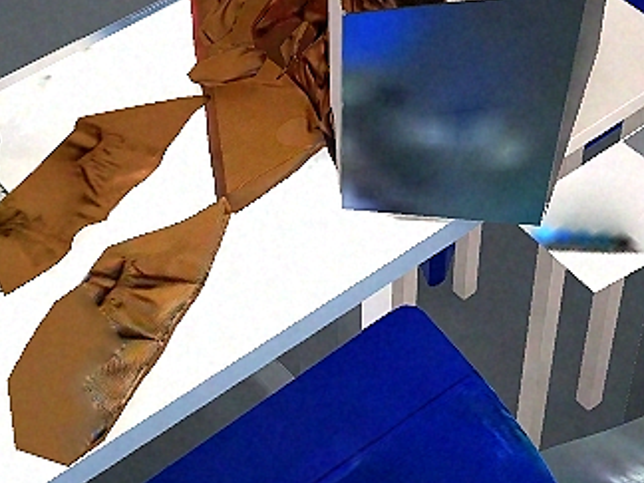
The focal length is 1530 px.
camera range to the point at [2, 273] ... 1.63 m.
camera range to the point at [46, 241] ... 1.66 m.
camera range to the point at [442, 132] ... 1.57 m.
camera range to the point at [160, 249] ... 1.64 m.
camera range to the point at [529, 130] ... 1.58 m.
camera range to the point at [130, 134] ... 1.77 m.
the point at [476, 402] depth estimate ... 1.63 m.
